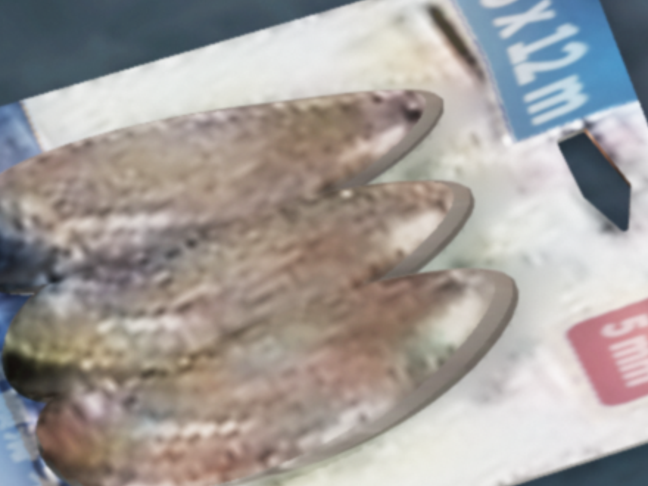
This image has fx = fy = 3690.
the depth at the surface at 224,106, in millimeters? The range from the camera to the surface at 224,106 is 830 mm.
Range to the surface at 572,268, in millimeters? From the viewpoint of this photo, the surface at 572,268 is 813 mm away.
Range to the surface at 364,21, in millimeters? The depth of the surface at 364,21 is 841 mm.
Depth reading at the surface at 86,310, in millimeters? From the lens, the surface at 86,310 is about 792 mm away.
